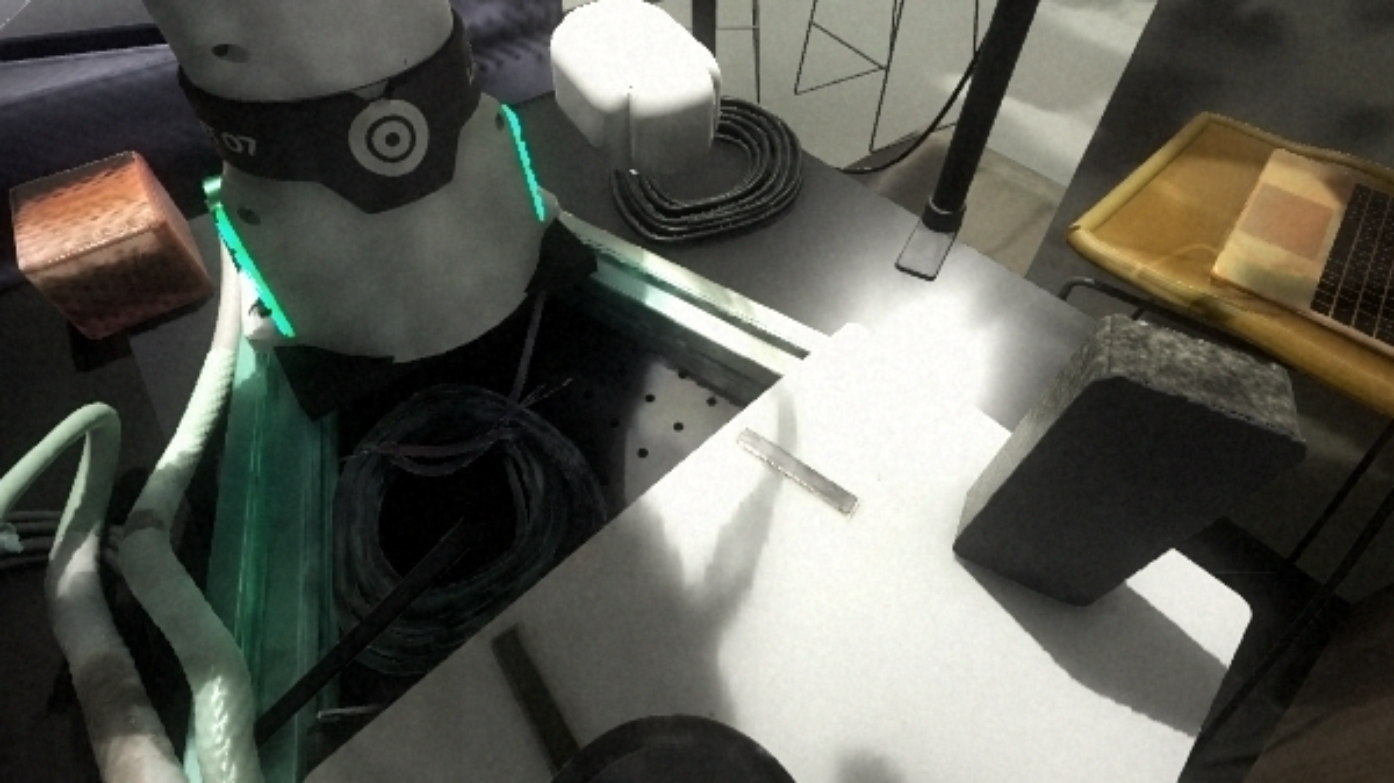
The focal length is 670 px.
Q1. Width of the white case please.
A1. I'd say 15.6 centimeters.

Q2. How far is the yellow chair at (x=1148, y=238) from the laptop at (x=1357, y=247)?
A2. roughly 21.2 centimeters

Q3. Is the yellow chair at (x=1148, y=238) or the grey block the nearer one?
A3. Should be the grey block.

